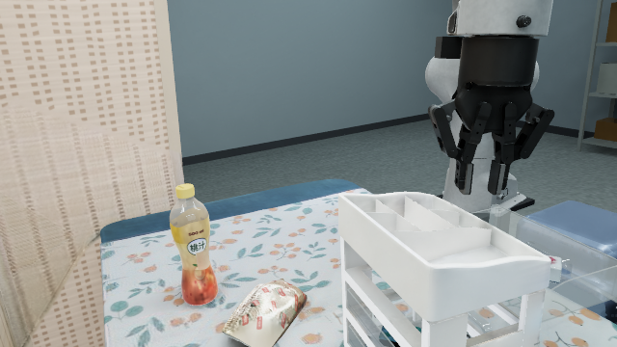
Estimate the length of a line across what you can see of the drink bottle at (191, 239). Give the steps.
True size ~ 19.7 cm
Opposite edges: (186, 198), (201, 305)
Size in the image = sqrt((201 - 186)**2 + (305 - 198)**2) = 108 px
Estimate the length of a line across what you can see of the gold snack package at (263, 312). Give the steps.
True size ~ 9.2 cm
Opposite edges: (244, 298), (287, 329)
Size in the image = sqrt((287 - 244)**2 + (329 - 298)**2) = 53 px
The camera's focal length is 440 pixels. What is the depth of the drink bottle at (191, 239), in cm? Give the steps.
Distance = focal length * true size / size in the image = 440 * 19.7 / 108 = 80.3 cm
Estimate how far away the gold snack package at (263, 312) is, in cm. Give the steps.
Distance = focal length * true size / size in the image = 440 * 9.2 / 53 = 76.4 cm
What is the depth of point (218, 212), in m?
1.200
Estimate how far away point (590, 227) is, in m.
0.928
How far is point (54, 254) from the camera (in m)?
1.141
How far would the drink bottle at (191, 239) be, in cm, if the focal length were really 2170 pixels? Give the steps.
Distance = focal length * true size / size in the image = 2170 * 19.7 / 108 = 395.8 cm
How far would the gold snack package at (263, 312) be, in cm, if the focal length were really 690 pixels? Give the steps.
Distance = focal length * true size / size in the image = 690 * 9.2 / 53 = 119.8 cm
